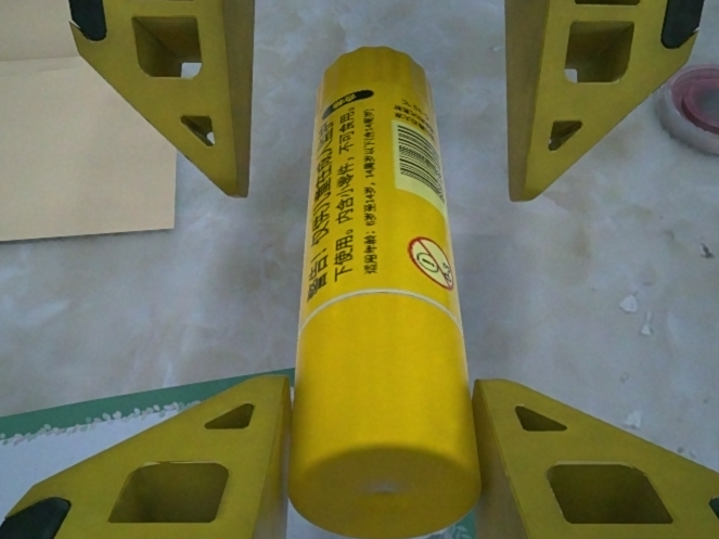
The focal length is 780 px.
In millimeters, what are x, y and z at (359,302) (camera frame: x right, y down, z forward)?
(0, 5, 108)

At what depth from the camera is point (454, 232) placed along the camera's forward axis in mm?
316

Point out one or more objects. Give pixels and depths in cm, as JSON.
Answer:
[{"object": "yellow glue stick", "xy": [385, 199], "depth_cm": 12.4}, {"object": "yellow cylinder", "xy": [414, 440], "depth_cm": 9.3}]

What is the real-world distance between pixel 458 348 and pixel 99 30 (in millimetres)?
80

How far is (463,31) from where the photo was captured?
38.7 cm

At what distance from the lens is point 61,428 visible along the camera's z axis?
26.6 cm

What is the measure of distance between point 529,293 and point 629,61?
175mm

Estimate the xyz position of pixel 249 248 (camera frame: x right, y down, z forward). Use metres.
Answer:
(-0.044, -0.008, 0.310)

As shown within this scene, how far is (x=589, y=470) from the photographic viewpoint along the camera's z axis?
0.089 metres

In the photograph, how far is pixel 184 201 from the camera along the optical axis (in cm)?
32.4

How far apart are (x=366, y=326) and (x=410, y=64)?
0.243 feet

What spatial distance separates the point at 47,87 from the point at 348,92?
255 millimetres

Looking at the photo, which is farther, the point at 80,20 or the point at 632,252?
the point at 632,252

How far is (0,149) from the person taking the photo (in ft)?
1.093

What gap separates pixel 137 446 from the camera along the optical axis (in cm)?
9.1

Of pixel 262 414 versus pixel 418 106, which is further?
pixel 418 106

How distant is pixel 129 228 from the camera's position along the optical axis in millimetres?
313

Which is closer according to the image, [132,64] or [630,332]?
[132,64]
